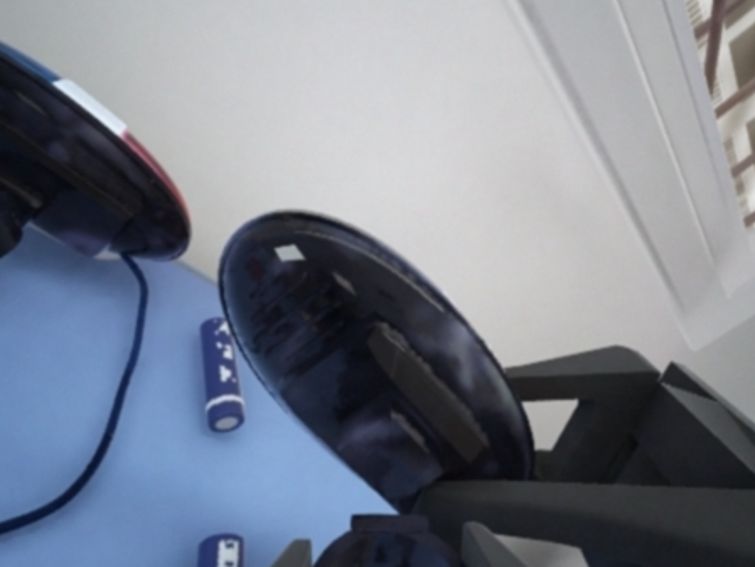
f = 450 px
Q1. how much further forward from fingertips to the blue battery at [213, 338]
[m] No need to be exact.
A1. 0.12

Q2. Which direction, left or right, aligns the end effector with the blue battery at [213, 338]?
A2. left

